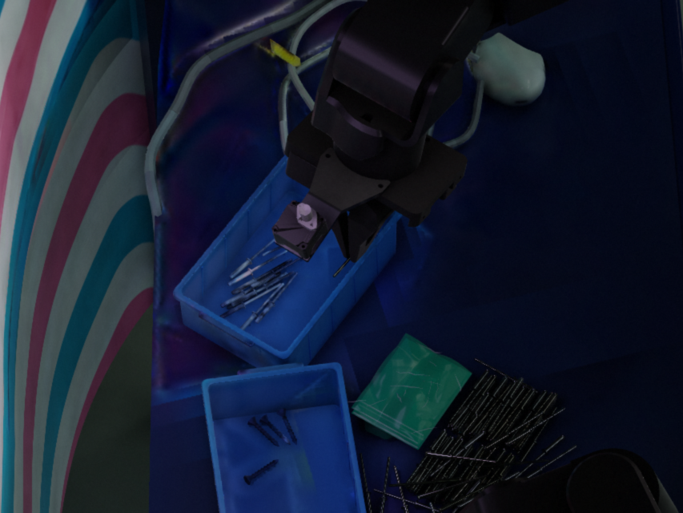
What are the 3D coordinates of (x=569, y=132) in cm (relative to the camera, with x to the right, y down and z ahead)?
(16.0, -8.7, 233.1)

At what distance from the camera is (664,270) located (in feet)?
7.45

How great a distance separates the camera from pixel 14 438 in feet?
7.70

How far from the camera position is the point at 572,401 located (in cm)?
221.8

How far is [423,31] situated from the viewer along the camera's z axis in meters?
2.04

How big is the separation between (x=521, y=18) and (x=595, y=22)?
30.0cm

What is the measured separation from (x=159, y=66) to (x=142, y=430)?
0.75 m

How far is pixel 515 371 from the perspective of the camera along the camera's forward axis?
2.23 m

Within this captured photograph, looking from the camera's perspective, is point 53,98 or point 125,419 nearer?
point 53,98

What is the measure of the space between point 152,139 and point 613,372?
0.36 metres

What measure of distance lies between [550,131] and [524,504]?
55.7 centimetres

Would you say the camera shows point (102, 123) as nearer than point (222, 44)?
No

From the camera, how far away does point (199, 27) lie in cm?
238.1

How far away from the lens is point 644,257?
7.469ft

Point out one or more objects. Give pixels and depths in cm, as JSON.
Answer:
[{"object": "grey cables", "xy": [266, 32], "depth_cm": 237.0}, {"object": "cable", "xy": [283, 111], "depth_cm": 233.5}]

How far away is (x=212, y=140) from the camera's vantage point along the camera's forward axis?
233.0cm

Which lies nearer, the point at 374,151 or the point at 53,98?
the point at 374,151

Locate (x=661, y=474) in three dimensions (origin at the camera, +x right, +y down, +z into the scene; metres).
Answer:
(0.211, 0.144, 2.188)
